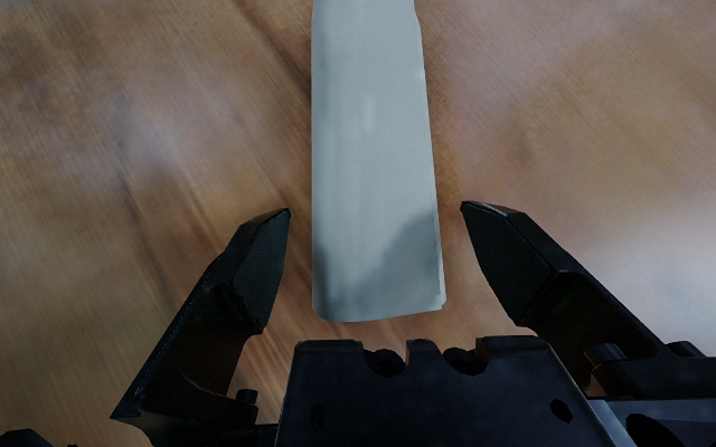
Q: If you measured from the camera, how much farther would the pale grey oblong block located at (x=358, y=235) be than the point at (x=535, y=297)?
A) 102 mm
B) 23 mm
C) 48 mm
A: B
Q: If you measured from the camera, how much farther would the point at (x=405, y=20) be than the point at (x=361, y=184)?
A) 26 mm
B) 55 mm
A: A
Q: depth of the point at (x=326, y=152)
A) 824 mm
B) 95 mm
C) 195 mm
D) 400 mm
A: B
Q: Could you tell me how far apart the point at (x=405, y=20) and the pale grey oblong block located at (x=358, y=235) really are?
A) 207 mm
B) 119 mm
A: B
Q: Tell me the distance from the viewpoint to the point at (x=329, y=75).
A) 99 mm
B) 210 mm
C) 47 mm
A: A
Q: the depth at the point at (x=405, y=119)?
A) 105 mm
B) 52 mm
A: A
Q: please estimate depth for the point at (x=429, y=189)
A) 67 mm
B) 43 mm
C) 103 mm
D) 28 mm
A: C
